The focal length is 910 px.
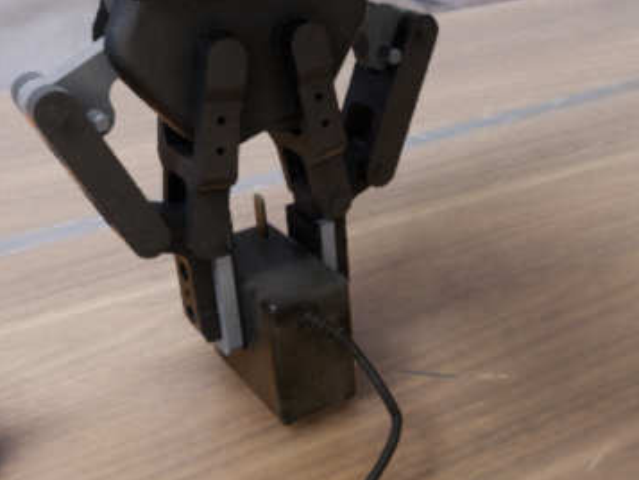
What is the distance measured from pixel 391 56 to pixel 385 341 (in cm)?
11.0

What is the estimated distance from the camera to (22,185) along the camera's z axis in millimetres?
506

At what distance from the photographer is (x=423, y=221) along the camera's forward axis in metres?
0.429

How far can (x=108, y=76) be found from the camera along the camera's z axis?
0.253 meters

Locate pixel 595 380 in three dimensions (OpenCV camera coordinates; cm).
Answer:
(9.5, 4.8, 31.0)

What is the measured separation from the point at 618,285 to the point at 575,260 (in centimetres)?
2.6

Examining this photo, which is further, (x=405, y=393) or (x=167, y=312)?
(x=167, y=312)

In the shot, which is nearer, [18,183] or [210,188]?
[210,188]

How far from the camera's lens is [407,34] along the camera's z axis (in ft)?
0.950

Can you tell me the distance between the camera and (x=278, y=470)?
28.4 centimetres

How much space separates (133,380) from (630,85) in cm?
39.9

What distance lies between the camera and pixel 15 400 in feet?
1.078

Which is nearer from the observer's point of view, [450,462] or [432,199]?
[450,462]

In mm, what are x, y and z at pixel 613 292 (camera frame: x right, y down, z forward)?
(117, 21, 359)

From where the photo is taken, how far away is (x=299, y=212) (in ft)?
1.021

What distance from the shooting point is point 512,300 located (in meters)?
0.360

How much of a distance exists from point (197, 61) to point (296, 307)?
0.080 metres

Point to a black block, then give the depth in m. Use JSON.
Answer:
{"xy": [310, 298], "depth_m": 0.283}
